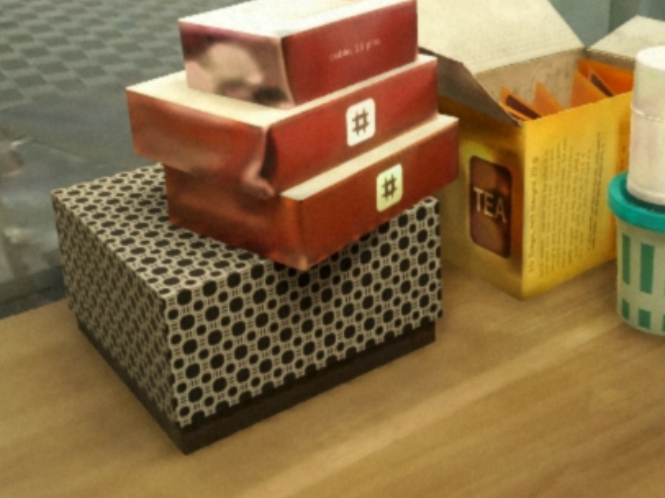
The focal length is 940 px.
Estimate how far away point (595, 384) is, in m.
0.35
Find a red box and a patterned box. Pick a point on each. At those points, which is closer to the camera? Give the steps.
Red box: pixel (246, 218), depth ≈ 31.5 cm
Patterned box: pixel (392, 348), depth ≈ 36.0 cm
Depths: 31.5 < 36.0
Answer: red box
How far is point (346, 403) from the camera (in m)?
0.34
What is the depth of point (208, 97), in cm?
31.5
